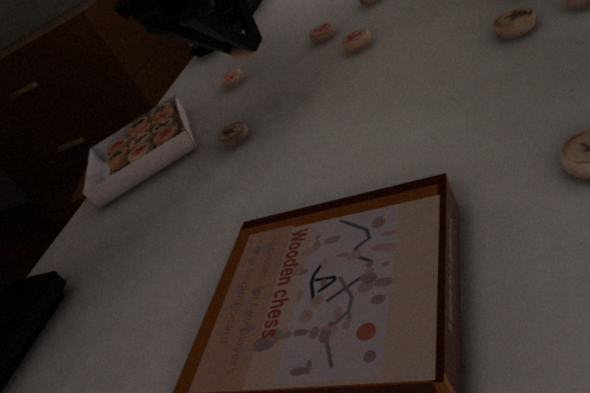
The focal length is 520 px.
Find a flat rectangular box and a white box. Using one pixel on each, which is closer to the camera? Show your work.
Flat rectangular box: at (341, 282), depth ≈ 22.8 cm
White box: at (102, 177), depth ≈ 54.6 cm
Comparison: 22.8 < 54.6
Answer: flat rectangular box
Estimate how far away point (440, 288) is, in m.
0.199
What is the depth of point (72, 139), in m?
2.092
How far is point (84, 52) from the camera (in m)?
1.801
